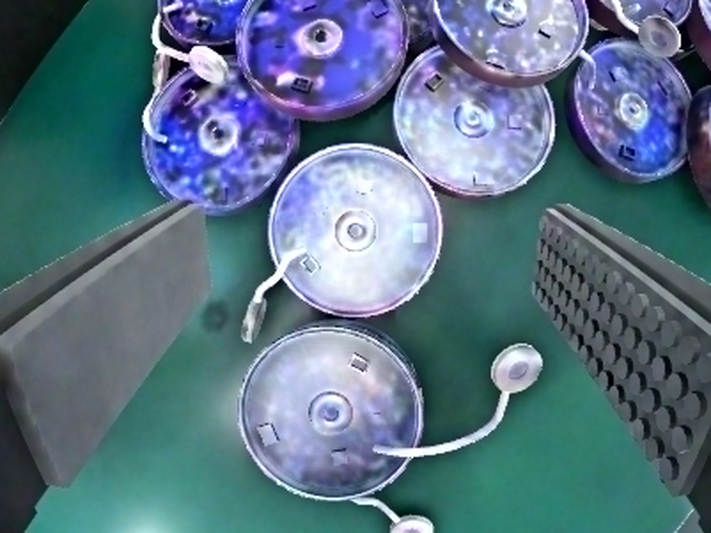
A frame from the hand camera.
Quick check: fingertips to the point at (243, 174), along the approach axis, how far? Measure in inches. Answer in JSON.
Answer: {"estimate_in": 2.6}
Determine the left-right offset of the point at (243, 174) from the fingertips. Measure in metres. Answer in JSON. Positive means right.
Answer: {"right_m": -0.048}
